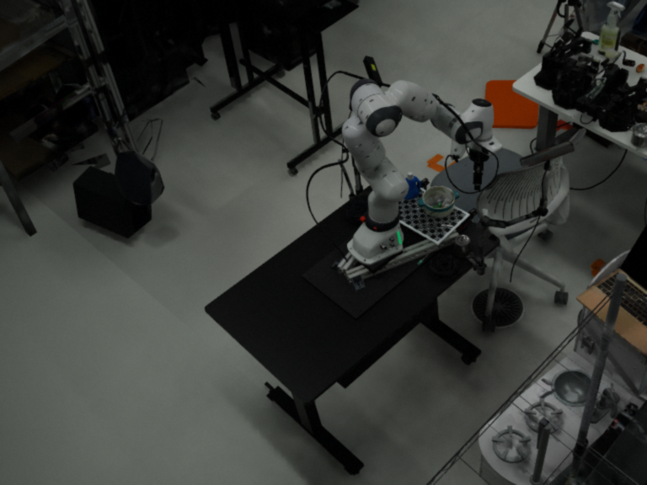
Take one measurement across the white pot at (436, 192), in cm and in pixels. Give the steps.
True size ≈ 13.3 cm
Edge pixels: (423, 194), (454, 208)
Size in the image = √((454 − 423)² + (208 − 194)²) = 34 px
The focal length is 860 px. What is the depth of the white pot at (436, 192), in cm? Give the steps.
Distance = focal length × true size ÷ size in the image = 860 × 13.3 ÷ 34 = 336.4 cm
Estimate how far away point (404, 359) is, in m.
3.943
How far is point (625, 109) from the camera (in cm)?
383.0
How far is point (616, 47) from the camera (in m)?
4.180
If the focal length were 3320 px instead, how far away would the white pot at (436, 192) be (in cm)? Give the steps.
Distance = focal length × true size ÷ size in the image = 3320 × 13.3 ÷ 34 = 1298.7 cm
